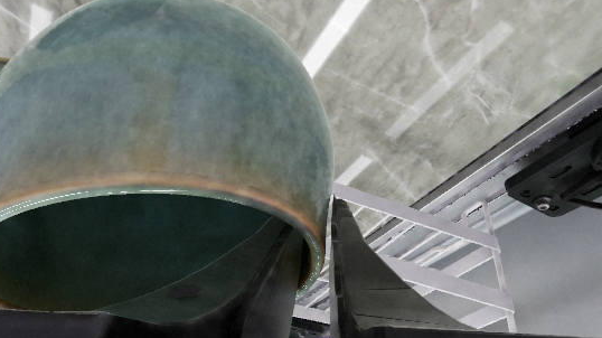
If the gripper moves 2cm in the direction it points, is it still short of the white wire dish rack at (451,281), or not? Write 1 for yes and 0 for no.
1
The white wire dish rack at (451,281) — left of the gripper or not? Write 1 for yes and 0 for no.
0
